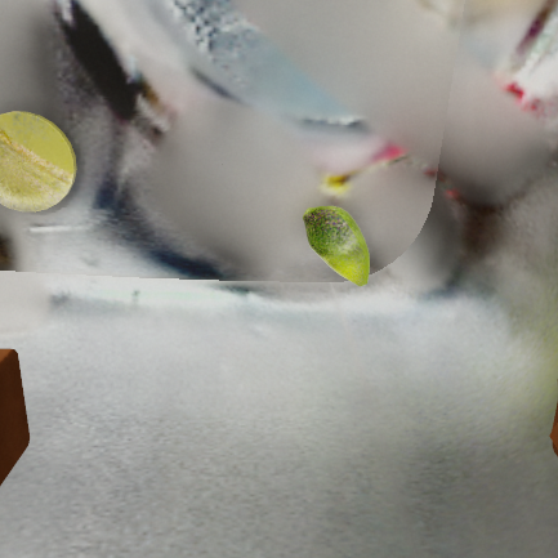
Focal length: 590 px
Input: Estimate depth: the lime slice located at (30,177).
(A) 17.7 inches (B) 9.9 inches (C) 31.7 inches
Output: B
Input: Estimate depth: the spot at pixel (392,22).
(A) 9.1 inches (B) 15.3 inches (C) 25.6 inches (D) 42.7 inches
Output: A
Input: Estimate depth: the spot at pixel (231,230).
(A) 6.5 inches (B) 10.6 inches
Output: B
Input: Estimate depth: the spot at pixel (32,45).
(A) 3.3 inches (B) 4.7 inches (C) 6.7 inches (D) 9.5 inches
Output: D
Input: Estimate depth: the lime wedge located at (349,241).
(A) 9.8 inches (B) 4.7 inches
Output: A
